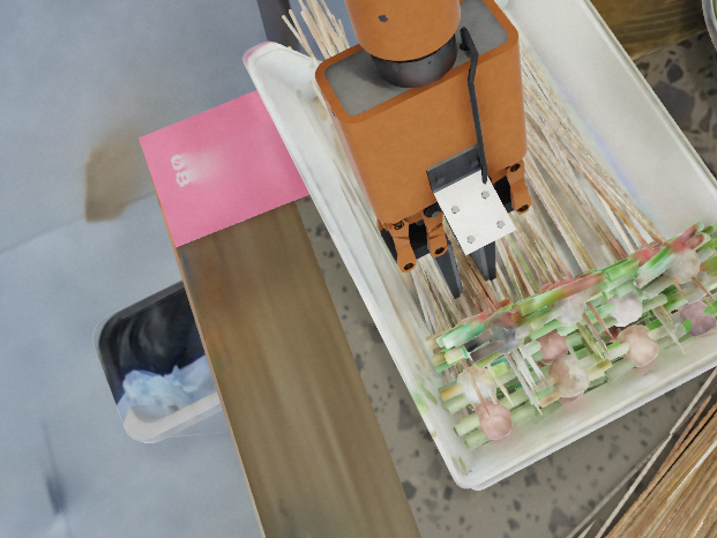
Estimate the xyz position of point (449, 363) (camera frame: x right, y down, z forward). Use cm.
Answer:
(5.6, 5.8, 51.5)

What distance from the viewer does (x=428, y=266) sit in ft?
1.843

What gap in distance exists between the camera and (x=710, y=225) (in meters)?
0.539

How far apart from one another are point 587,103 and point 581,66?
2.7 centimetres

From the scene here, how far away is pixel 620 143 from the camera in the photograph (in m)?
0.594

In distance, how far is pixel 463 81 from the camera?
34.8 centimetres

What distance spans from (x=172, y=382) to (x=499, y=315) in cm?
87.1

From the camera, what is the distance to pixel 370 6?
0.996 ft

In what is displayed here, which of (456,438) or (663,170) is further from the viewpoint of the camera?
(663,170)

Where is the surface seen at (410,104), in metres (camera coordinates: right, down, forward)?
(0.022, -0.068, 0.346)

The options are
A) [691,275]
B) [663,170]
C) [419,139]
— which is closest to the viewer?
[419,139]

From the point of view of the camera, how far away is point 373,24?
312 millimetres

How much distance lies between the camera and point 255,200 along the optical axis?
646 mm

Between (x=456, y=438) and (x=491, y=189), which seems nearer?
(x=491, y=189)

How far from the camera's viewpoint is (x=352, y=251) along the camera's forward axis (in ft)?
1.852

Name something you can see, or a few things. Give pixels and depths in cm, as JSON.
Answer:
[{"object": "skewered food", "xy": [478, 346], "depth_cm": 49.3}, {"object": "white tray", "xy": [294, 71], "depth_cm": 63.6}]

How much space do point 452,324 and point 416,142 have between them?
0.678 feet

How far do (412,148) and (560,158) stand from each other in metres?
0.265
